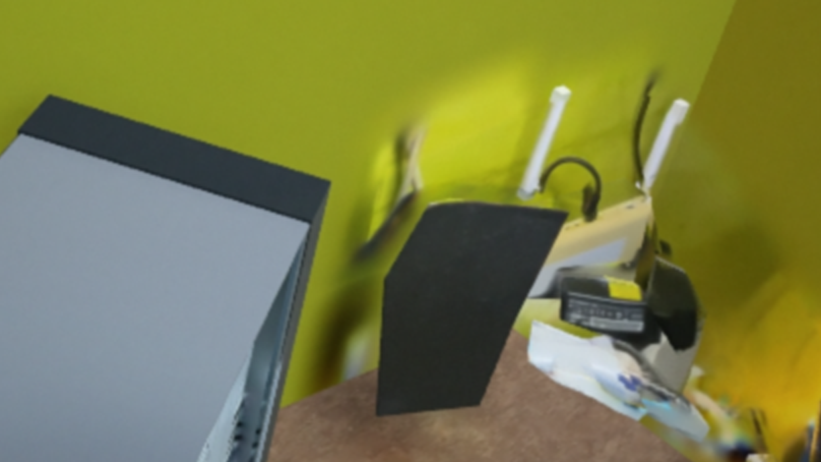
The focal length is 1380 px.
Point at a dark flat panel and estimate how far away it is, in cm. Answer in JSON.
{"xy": [443, 323], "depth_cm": 117.1}
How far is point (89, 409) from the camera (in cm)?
61.4
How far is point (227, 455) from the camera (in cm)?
84.6
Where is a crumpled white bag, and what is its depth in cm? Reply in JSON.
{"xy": [603, 382], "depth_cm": 118.7}
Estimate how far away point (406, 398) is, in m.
1.167
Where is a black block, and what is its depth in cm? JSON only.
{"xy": [631, 313], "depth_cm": 127.2}
